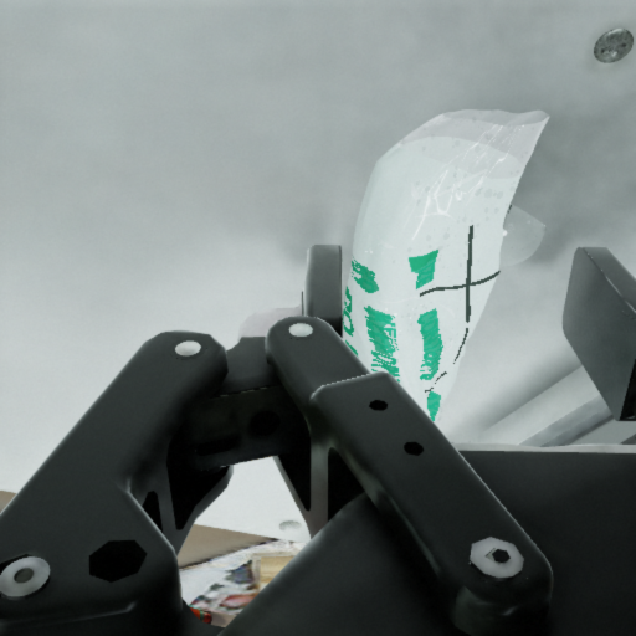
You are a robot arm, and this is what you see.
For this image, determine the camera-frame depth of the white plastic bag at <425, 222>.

5.6 inches

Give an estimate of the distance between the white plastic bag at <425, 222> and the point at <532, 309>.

2.8 inches

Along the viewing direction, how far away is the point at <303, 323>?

4.8 inches

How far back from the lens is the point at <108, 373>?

8.9 inches

